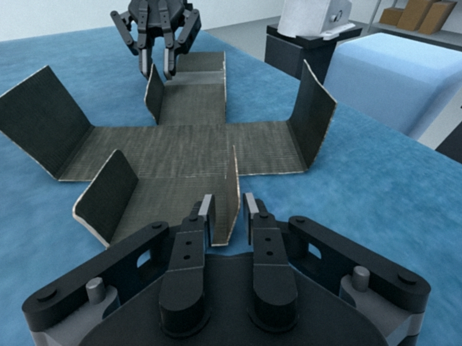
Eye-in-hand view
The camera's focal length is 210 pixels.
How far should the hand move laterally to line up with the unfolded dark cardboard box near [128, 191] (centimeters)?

10.0 to the left

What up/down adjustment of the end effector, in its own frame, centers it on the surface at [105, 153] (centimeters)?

2.3 up

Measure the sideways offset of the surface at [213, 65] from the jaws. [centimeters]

3.1 to the left

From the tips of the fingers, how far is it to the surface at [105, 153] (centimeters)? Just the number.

19.4

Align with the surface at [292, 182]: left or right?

right

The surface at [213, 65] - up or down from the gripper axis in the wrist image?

up

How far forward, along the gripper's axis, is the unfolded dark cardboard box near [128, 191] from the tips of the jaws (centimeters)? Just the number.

5.5

